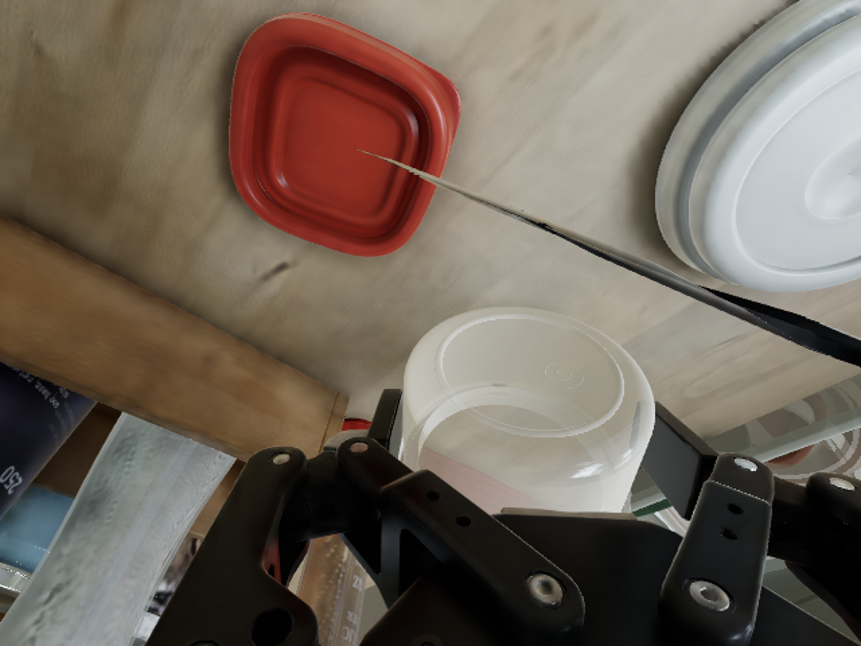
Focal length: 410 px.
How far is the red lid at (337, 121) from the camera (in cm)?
12.8
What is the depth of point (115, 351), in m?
0.16
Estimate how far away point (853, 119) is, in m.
0.11
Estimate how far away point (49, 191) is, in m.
0.15
